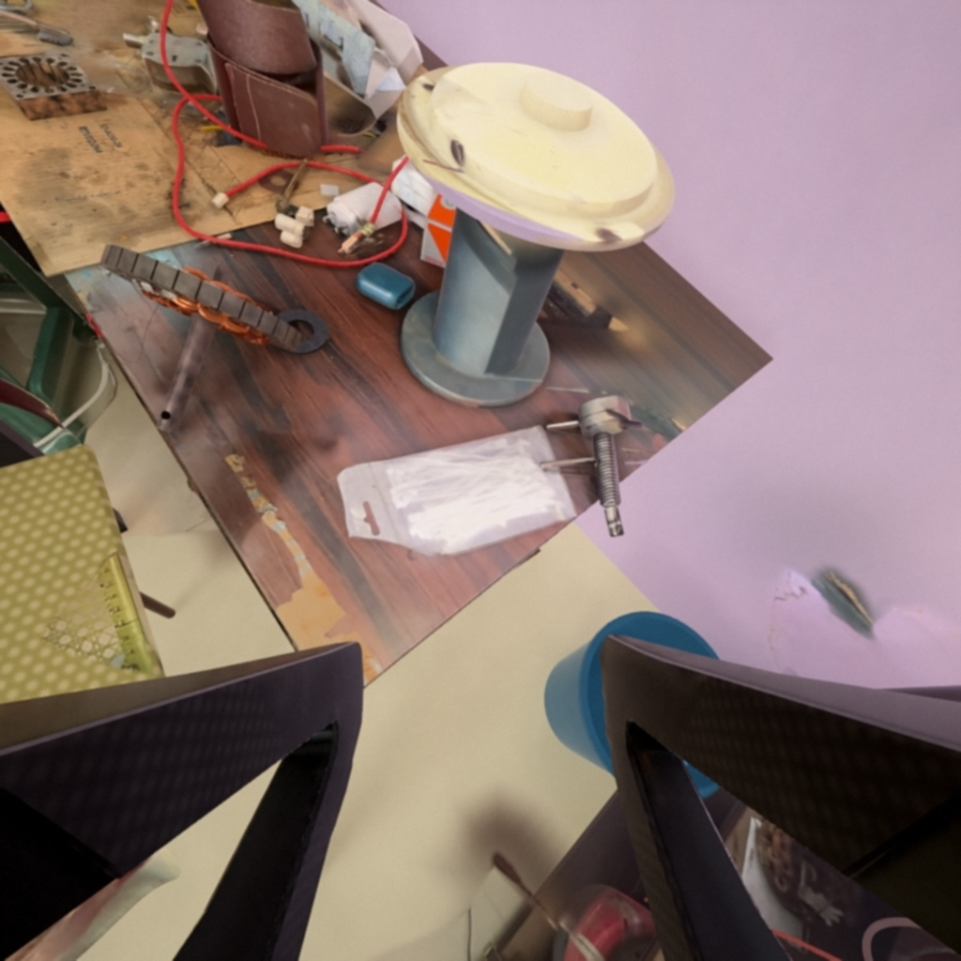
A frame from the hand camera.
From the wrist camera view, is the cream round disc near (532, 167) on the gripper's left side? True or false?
false
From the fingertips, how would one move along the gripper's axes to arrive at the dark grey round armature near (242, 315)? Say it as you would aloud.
one hundred fifty-five millimetres to the left / one hundred eleven millimetres up / two hundred thirty-one millimetres forward
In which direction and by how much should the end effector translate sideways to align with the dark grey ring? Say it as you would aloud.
one hundred fifty-four millimetres to the left
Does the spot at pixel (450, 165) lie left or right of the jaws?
left
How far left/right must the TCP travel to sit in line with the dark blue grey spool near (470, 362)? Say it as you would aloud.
nine millimetres to the left
